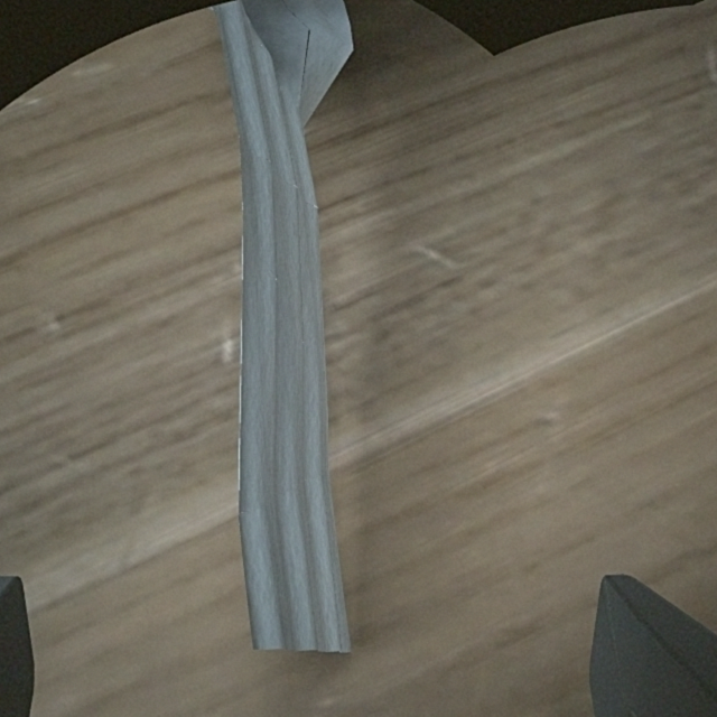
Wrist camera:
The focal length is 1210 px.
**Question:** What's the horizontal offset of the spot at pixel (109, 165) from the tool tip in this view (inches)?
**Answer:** Left by 1.5 inches.

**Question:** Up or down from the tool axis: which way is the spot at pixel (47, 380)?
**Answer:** Down.

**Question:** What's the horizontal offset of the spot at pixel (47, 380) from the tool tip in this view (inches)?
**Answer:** Left by 1.7 inches.

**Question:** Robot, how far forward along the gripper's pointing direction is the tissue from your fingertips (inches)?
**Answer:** 1.0 inches.

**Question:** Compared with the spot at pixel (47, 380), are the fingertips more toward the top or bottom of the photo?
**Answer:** Bottom.

